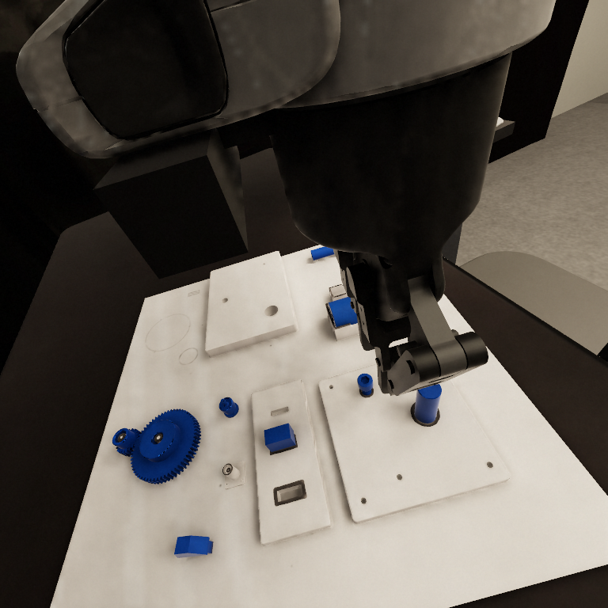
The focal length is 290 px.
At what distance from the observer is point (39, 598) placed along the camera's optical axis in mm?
220

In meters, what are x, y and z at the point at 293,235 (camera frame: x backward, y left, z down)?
(-0.488, 0.018, -0.114)

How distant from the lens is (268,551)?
0.667 feet

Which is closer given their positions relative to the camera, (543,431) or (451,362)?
(451,362)

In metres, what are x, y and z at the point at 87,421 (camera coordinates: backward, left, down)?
(-0.322, 0.237, 0.129)

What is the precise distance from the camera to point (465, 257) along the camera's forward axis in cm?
144.7

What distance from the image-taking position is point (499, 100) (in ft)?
0.265

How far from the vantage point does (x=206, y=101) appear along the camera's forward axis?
64mm

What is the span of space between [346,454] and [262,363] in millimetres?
128

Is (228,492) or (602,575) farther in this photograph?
(228,492)

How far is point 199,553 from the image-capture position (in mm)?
197

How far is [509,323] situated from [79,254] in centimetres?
77.2

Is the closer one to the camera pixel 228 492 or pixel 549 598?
pixel 549 598

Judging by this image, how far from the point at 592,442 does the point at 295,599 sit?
229mm

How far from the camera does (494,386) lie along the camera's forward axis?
0.803 feet

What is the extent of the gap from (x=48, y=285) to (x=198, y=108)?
682mm

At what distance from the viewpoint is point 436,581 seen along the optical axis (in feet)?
0.576
